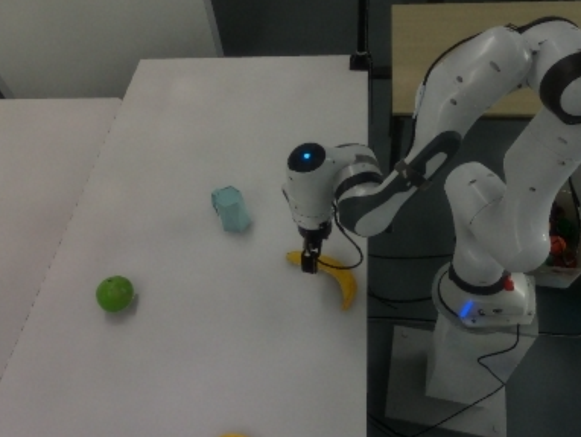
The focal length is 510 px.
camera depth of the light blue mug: 1.27 m
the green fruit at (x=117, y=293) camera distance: 1.17 m
